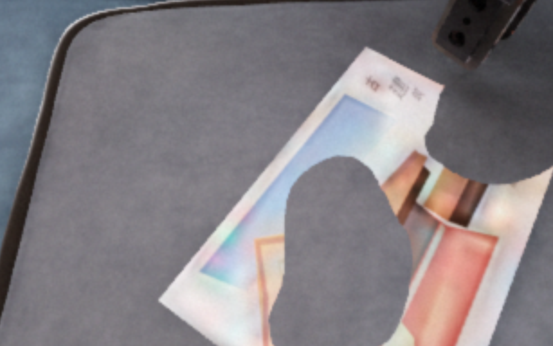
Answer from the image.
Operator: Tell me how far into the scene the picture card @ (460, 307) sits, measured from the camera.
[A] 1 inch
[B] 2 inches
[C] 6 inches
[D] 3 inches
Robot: [C]
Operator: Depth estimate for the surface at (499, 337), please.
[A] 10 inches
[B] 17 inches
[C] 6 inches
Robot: [C]
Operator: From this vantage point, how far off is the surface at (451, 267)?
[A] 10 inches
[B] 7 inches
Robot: [B]
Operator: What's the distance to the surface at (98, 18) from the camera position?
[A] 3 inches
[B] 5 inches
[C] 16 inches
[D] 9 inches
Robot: [D]
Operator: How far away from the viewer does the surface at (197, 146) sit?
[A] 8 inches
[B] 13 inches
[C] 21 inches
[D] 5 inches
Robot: [A]
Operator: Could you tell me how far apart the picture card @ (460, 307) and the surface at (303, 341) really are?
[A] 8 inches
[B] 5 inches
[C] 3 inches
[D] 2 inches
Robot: [D]
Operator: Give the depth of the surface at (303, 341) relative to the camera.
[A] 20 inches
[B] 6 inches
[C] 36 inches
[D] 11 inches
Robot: [B]
